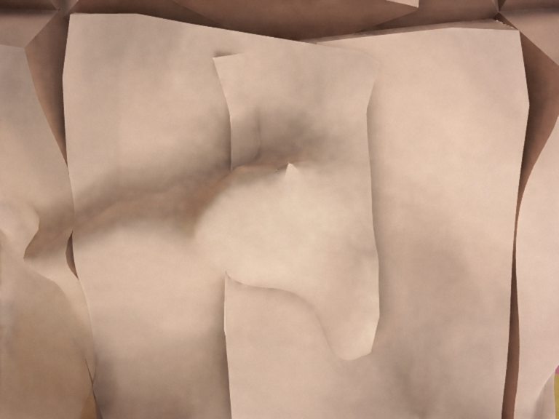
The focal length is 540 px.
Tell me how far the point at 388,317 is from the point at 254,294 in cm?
2.1

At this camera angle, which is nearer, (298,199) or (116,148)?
(298,199)

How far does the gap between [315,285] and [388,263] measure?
1.3 cm

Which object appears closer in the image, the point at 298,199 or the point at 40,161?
the point at 298,199

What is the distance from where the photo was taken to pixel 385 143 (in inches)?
3.47

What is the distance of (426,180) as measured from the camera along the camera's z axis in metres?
0.091

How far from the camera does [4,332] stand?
0.163 m

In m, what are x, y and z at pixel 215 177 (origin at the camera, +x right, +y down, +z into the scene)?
(-0.010, -0.005, 0.086)

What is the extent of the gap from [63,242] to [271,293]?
0.137ft

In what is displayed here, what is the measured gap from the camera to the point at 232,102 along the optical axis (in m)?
0.083

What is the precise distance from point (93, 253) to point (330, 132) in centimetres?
4.7

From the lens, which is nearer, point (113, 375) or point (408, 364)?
point (408, 364)

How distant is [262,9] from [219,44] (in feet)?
0.056

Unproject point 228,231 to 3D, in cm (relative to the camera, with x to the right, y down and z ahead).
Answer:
(-0.7, 0.3, 7.8)

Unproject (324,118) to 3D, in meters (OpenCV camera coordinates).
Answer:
(0.007, -0.014, 0.081)

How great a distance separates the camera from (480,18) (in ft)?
0.360

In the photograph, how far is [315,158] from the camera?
0.254ft

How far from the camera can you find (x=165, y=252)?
0.287 feet

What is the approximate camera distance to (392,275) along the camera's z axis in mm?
86

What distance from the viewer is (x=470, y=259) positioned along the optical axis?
9.1 centimetres

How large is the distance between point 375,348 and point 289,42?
49mm
